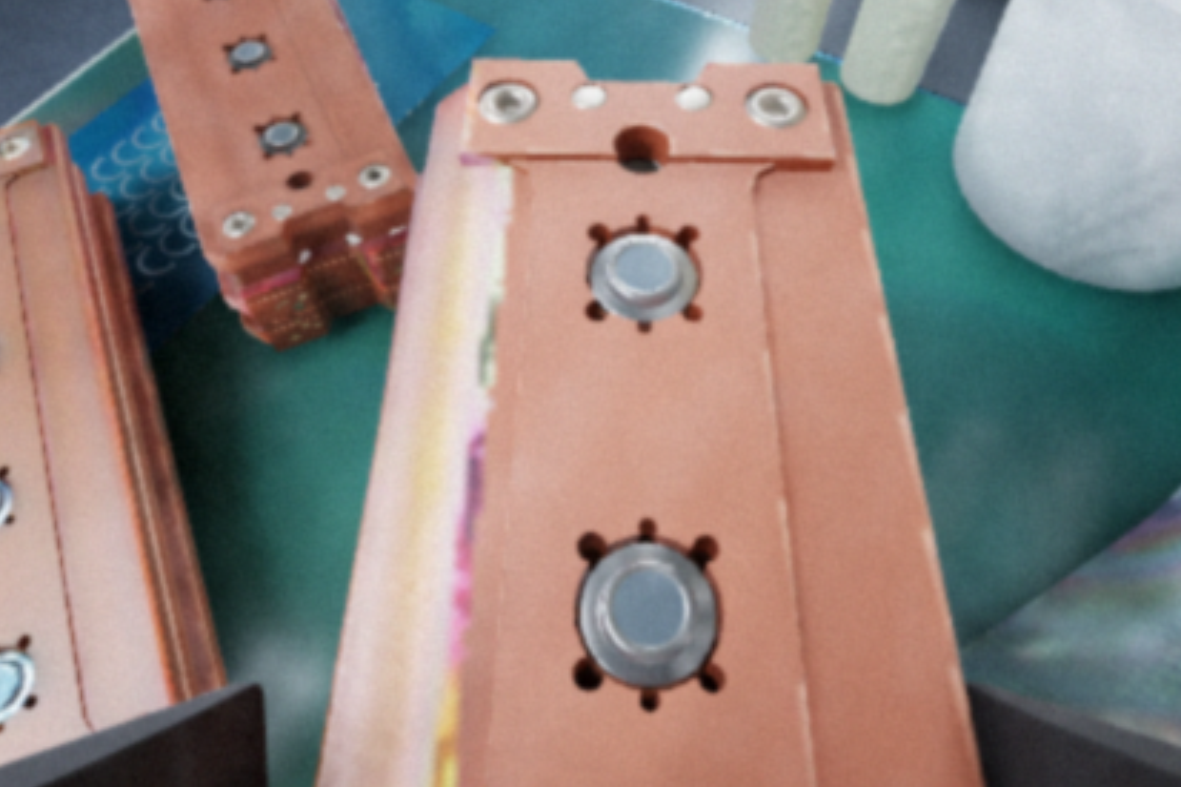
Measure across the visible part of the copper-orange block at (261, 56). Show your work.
Actual size ≈ 5.9 cm
Endpoints: (157, 91), (342, 29)
Size in pixels = √((342 - 157)² + (91 - 29)²) = 195 px
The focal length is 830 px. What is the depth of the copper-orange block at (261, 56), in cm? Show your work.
Distance from the camera = focal length · actual size / size in pixels = 830 · 5.9 / 195 = 25.1 cm
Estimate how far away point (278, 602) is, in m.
0.213
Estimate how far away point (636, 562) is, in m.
0.082
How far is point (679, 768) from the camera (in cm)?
7.3
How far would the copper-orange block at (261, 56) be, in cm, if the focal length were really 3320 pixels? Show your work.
Distance from the camera = focal length · actual size / size in pixels = 3320 · 5.9 / 195 = 100.5 cm
